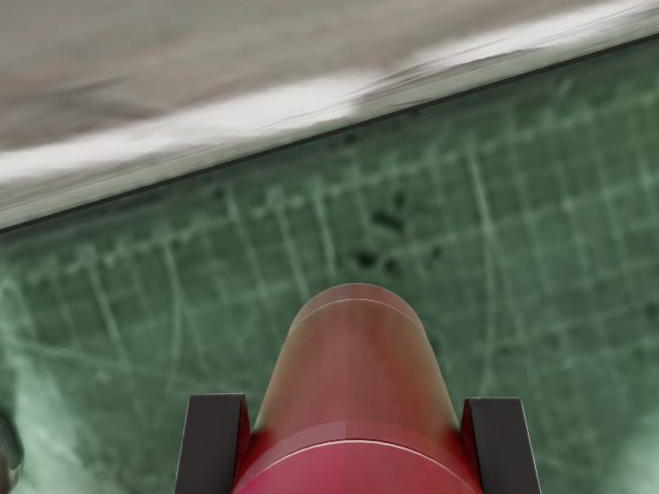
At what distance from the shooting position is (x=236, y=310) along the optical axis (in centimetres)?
21.2

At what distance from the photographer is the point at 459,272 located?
0.688ft

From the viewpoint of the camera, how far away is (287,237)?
20.9 cm

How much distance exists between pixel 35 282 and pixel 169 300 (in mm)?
35

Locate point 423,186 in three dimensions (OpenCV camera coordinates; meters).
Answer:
(0.024, -0.015, 0.207)

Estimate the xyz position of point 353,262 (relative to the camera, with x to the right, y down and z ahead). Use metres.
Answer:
(0.006, 0.004, 0.210)

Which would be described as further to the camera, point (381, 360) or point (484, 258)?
point (484, 258)

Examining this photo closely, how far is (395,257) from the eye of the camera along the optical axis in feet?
0.688

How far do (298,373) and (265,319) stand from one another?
4.09 inches

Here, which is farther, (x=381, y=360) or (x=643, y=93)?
(x=643, y=93)

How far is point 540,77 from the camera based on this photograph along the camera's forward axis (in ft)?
0.664

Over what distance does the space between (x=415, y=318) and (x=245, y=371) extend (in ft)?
0.238

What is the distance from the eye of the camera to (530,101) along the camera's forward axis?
0.667 feet

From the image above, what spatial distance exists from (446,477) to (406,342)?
0.050 metres

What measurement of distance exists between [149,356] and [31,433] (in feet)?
0.128

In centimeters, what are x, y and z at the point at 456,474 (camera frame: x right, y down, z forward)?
(1.3, 2.3, 8.0)

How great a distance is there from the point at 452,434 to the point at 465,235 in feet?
0.389

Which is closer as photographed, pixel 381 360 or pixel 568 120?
pixel 381 360

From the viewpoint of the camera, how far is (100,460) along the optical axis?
219mm

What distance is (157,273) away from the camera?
0.211 meters

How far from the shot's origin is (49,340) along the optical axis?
0.214 m
